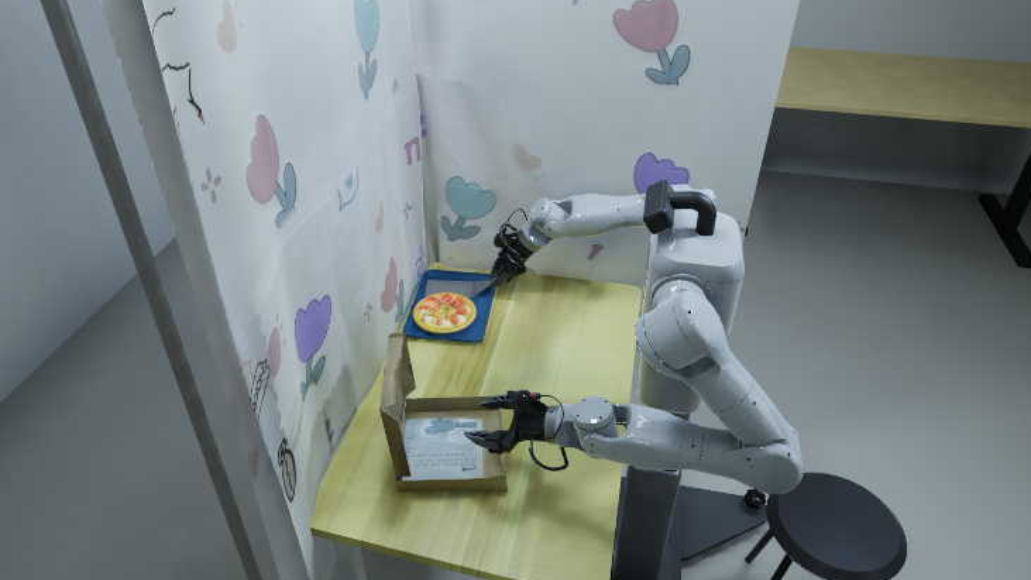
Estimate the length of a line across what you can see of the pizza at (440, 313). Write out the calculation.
Actual size ≈ 16.9 cm
Edges: (413, 313), (476, 313)
Apparent size = 476 - 413 = 63 px
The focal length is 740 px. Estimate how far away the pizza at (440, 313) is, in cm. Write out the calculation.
Distance from the camera = focal length · actual size / apparent size = 740 · 16.9 / 63 = 198.5 cm
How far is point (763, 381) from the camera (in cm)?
284.5
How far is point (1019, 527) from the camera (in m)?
2.319
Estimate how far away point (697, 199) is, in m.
1.332
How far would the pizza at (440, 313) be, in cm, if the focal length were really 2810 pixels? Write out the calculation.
Distance from the camera = focal length · actual size / apparent size = 2810 · 16.9 / 63 = 753.8 cm
